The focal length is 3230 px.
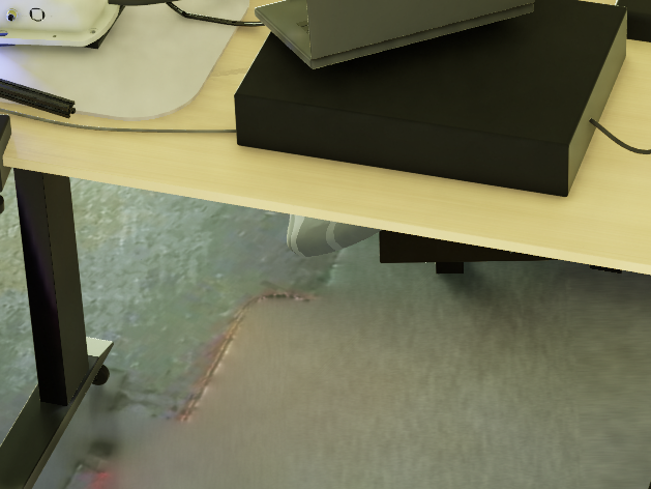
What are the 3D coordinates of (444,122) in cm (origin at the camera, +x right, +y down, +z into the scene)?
(16.3, -16.7, 442.4)

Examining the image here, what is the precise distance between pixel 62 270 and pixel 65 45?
64.6 cm

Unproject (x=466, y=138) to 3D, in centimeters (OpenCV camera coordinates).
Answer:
(19.3, -14.5, 441.6)

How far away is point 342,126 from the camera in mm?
4470

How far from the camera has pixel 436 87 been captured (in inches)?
176.82

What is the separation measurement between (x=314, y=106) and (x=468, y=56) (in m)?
0.244

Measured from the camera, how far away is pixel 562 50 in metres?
4.554

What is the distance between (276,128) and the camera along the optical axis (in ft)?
14.787

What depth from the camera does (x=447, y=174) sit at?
4.464 m

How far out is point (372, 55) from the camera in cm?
455.9

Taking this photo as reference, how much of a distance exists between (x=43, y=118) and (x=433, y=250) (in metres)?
1.234

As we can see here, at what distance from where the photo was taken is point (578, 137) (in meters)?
4.428

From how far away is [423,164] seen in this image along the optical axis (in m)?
4.465

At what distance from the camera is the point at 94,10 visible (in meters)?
4.755

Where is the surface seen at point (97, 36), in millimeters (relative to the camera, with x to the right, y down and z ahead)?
(-334, -304, 4741)
